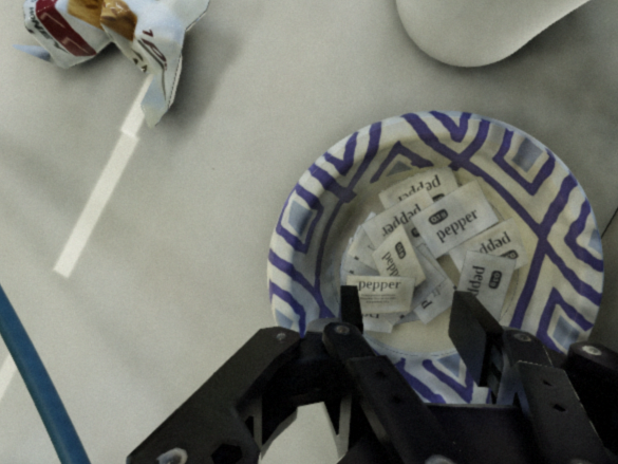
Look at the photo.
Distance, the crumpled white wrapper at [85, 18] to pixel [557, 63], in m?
0.231 m
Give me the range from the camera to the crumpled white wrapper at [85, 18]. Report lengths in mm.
192 mm
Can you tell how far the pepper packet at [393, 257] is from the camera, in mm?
193 mm
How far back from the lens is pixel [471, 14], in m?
0.133 m
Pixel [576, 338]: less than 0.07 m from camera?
no
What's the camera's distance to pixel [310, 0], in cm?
19.6 cm
